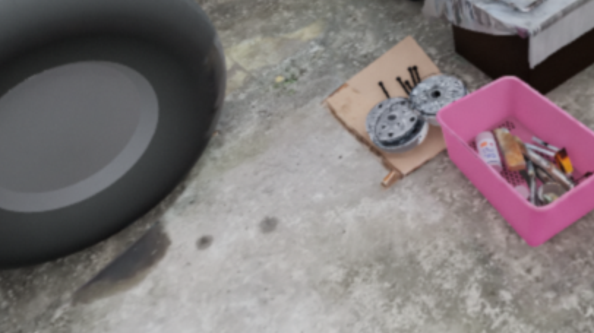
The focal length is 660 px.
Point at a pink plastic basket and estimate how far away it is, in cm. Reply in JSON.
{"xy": [508, 107], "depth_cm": 147.6}
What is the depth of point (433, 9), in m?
1.592
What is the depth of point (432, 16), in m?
1.650
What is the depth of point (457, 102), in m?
1.396
